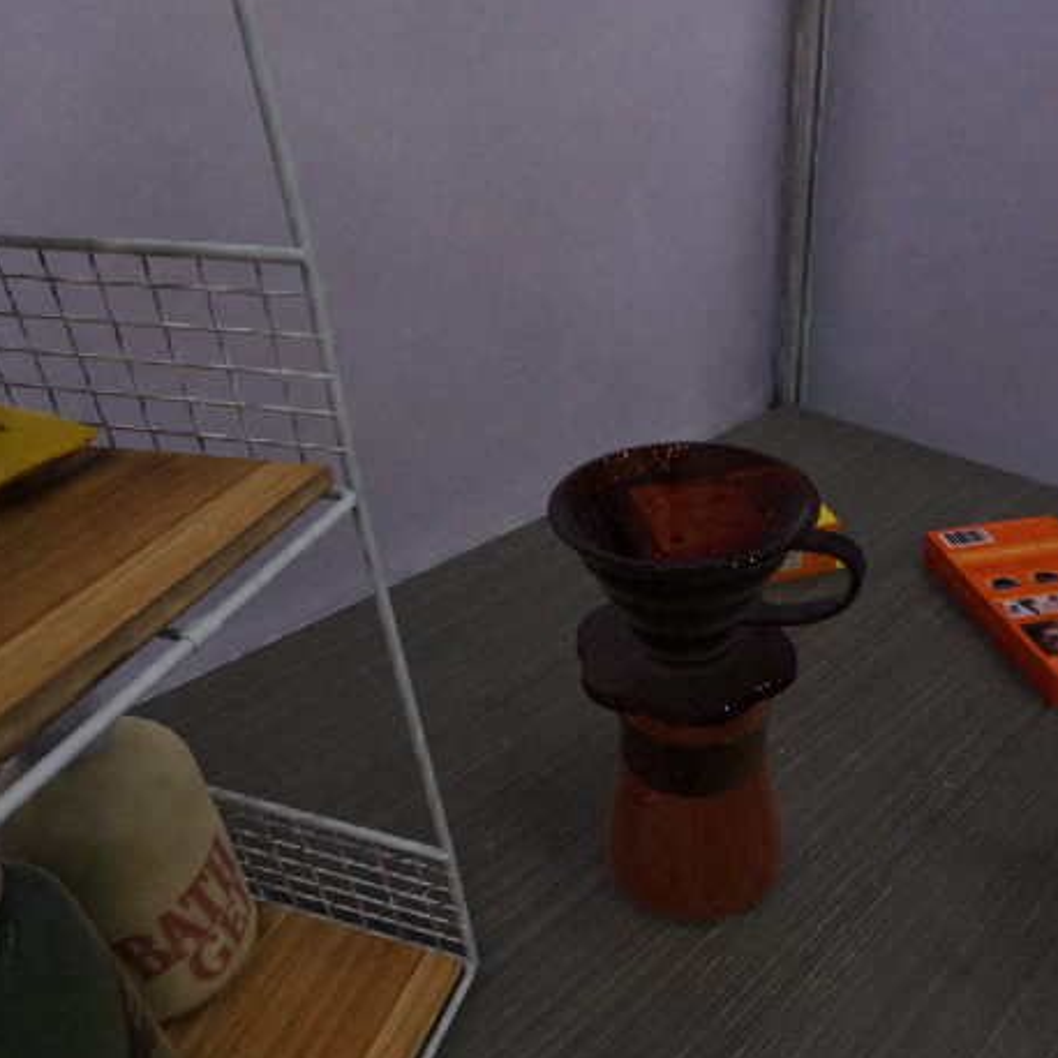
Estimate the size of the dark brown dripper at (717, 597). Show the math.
True size ≈ 12.2 cm
Edges: (687, 441), (741, 715)
Apparent size = sqrt((741 - 687)^2 + (715 - 441)^2) = 279 px
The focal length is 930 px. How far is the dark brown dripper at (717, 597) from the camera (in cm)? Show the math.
Distance from the camera = focal length * true size / apparent size = 930 * 12.2 / 279 = 40.7 cm
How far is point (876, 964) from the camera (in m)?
0.423
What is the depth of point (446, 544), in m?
0.784
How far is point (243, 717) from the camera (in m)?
0.590
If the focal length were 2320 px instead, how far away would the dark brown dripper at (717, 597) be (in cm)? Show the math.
Distance from the camera = focal length * true size / apparent size = 2320 * 12.2 / 279 = 101.4 cm
